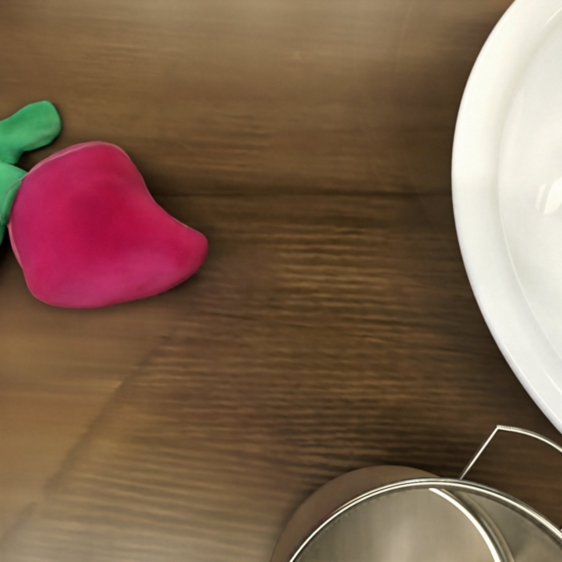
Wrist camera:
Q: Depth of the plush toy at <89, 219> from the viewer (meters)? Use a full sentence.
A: The camera sees the plush toy at <89, 219> at a depth of 0.197 m.
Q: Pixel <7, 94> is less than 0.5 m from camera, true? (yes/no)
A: yes
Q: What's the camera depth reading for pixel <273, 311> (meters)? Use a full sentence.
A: By my estimate, pixel <273, 311> is 0.231 m from the camera.
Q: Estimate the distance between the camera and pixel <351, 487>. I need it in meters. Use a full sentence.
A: Pixel <351, 487> lies at roughly 0.181 m from the camera.
